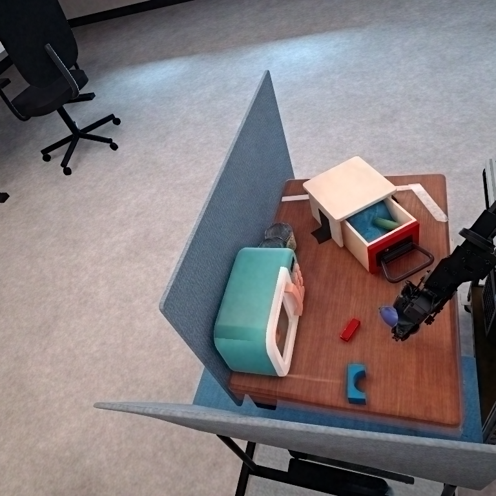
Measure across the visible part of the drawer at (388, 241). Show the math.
Actual size ~ 13.9 cm
Endpoints: (357, 258), (419, 226)
Size in pixels = sqrt((419 - 357)**2 + (258 - 226)**2) = 70 px
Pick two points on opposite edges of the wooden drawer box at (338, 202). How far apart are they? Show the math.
Actual size ~ 17.7 cm
Endpoints: (316, 220), (377, 172)
Size in pixels = sqrt((377 - 316)**2 + (220 - 172)**2) = 78 px
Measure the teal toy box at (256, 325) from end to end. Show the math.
Actual size ~ 23.4 cm
Endpoints: (246, 372), (274, 248)
Size in pixels = sqrt((274 - 246)**2 + (372 - 248)**2) = 127 px
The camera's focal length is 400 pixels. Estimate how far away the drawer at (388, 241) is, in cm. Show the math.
Distance = focal length * actual size / size in pixels = 400 * 13.9 / 70 = 79.4 cm
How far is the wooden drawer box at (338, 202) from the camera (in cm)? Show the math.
Distance = focal length * actual size / size in pixels = 400 * 17.7 / 78 = 90.8 cm
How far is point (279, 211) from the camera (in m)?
1.044
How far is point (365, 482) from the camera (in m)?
1.176
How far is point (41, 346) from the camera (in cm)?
186.4
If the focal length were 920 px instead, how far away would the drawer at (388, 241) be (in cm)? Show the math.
Distance = focal length * actual size / size in pixels = 920 * 13.9 / 70 = 182.7 cm
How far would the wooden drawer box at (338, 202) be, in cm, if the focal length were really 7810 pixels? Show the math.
Distance = focal length * actual size / size in pixels = 7810 * 17.7 / 78 = 1772.3 cm
